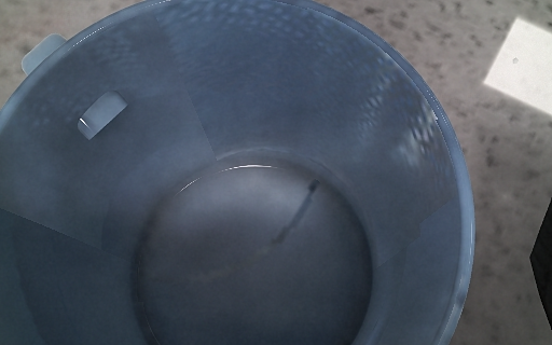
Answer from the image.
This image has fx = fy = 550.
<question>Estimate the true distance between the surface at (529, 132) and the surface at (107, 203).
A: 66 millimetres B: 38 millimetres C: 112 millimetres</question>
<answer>C</answer>
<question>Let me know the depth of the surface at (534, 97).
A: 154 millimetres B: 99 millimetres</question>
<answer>A</answer>
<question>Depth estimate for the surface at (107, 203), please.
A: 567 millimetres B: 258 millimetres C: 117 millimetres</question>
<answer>C</answer>
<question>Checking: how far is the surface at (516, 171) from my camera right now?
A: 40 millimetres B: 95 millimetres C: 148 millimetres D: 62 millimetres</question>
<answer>C</answer>
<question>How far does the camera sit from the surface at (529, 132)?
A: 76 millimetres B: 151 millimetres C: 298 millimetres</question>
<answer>B</answer>
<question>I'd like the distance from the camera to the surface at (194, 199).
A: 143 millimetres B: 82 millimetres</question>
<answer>A</answer>
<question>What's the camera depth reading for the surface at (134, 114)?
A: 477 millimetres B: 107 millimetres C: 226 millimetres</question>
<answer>B</answer>
